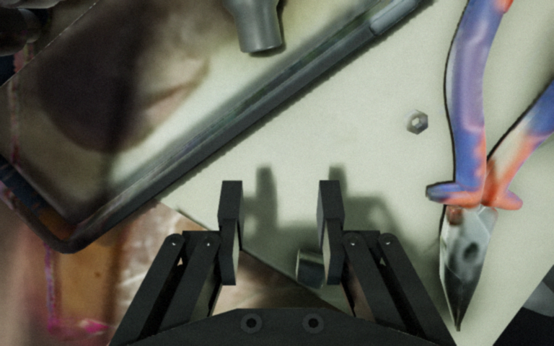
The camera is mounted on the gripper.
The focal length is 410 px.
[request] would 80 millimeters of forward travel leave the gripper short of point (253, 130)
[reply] no
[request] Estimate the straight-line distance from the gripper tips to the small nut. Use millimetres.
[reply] 76
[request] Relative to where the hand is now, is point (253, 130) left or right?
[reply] left
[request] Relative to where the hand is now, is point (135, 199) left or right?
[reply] left
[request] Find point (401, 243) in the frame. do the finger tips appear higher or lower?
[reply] higher
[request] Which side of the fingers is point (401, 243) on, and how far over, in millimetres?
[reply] 64 to the right
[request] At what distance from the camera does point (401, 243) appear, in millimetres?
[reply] 215
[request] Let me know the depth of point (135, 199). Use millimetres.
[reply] 178
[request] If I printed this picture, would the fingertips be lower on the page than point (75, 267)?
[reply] no
